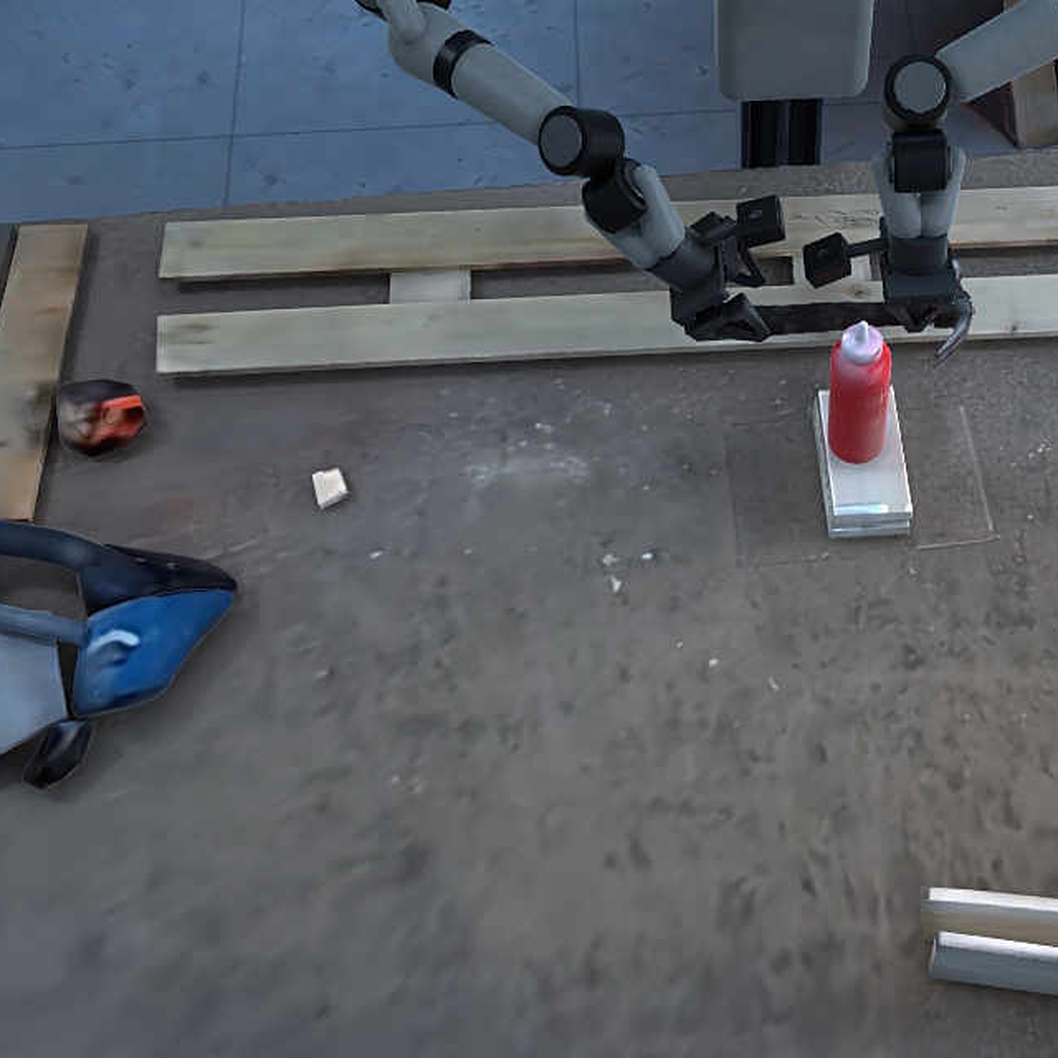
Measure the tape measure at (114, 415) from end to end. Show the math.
Real size ≈ 8.8 cm
Endpoints: (58, 422), (145, 412)
Size in pixels = √((145 − 58)² + (422 − 412)²) = 88 px
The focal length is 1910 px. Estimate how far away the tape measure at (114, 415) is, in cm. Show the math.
Depth = focal length × real size ÷ size in pixels = 1910 × 8.8 ÷ 88 = 191.0 cm
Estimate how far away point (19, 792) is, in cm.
174.7
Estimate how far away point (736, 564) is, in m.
1.875
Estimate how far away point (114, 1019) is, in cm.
163.2
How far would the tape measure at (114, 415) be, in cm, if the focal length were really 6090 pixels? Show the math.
Depth = focal length × real size ÷ size in pixels = 6090 × 8.8 ÷ 88 = 609.0 cm
